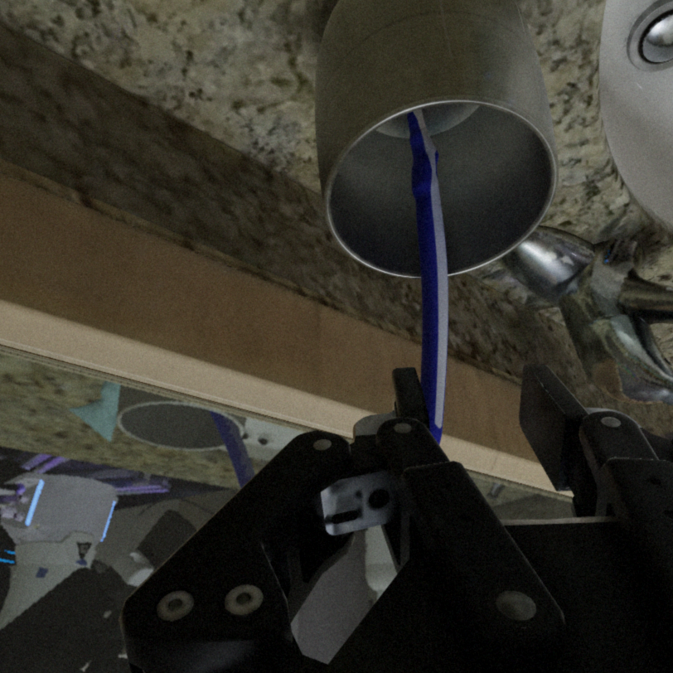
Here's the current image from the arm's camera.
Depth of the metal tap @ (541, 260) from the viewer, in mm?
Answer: 347 millimetres
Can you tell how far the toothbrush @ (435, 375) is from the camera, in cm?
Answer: 19.8 centimetres
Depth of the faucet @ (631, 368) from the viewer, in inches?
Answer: 12.3 inches
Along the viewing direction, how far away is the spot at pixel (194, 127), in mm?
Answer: 284 millimetres
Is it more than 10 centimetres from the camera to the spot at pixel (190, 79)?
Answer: yes
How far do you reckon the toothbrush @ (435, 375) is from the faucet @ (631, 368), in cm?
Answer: 18.2 centimetres
